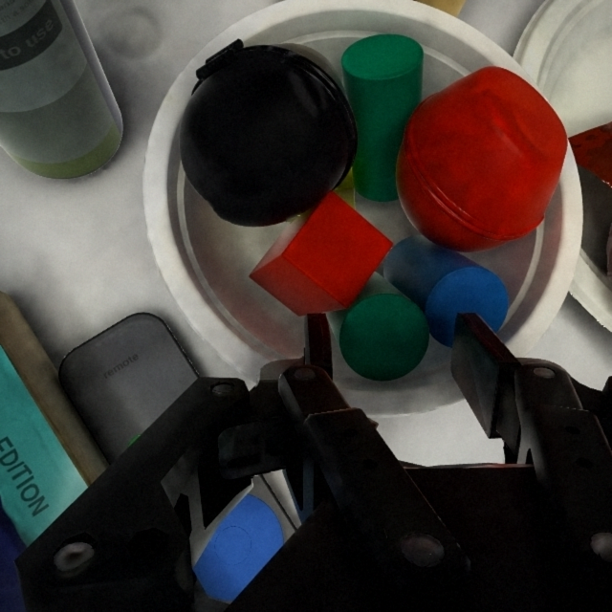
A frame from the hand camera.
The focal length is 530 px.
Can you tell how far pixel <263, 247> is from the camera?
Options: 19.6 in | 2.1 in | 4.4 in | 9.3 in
9.3 in

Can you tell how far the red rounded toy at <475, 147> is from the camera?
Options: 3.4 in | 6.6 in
6.6 in

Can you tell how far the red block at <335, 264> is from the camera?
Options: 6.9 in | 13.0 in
6.9 in

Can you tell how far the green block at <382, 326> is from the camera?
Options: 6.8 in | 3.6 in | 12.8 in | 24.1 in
6.8 in

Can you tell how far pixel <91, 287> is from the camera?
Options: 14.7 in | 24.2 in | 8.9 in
8.9 in

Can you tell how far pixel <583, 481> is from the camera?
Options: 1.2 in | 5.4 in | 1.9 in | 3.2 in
3.2 in

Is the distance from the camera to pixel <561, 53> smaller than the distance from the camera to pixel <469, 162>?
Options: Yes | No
No

